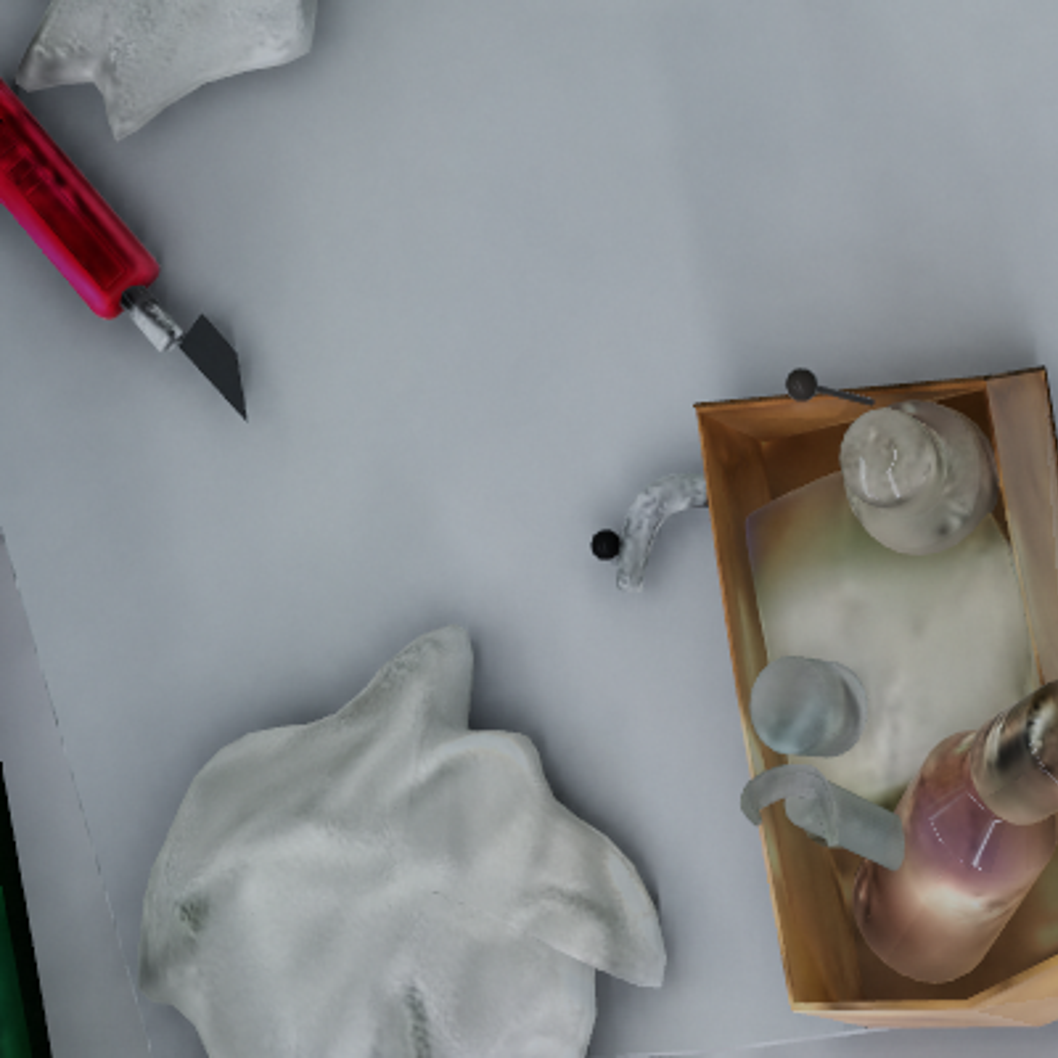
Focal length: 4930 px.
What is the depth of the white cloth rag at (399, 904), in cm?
97.9
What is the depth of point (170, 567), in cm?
100.5
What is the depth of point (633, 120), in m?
0.996
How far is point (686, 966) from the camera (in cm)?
96.5
